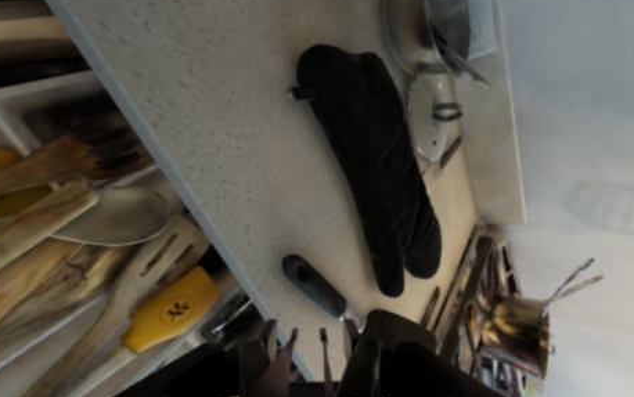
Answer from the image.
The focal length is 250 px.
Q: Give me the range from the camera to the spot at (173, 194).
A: 326 mm
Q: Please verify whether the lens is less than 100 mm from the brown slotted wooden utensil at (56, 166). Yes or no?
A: no
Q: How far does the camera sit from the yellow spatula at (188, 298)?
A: 282 mm
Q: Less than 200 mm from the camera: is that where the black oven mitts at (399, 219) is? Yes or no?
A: no
